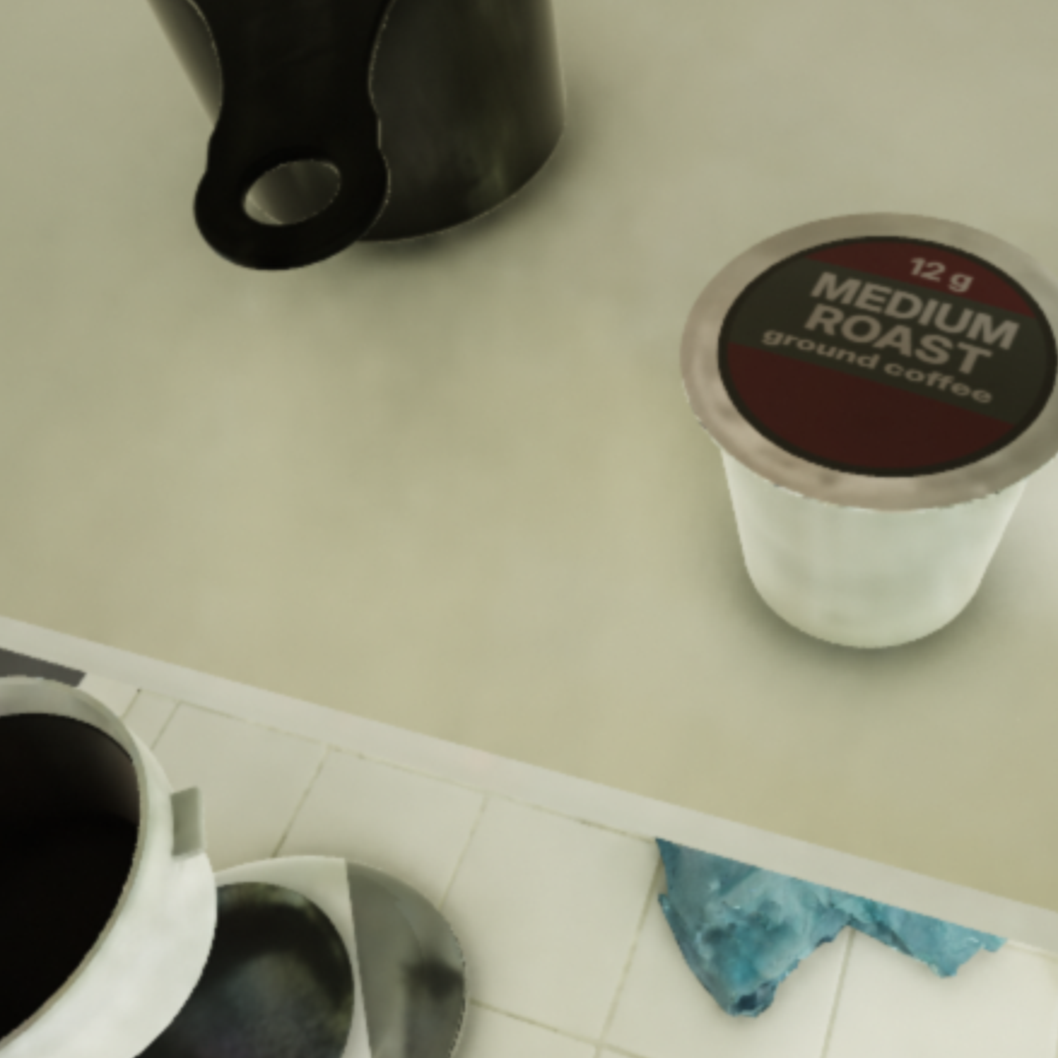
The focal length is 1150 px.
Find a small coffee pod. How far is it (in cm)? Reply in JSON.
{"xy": [878, 490], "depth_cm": 12.8}
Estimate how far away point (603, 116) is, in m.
0.244
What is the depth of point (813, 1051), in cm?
59.4
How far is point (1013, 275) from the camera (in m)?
0.145
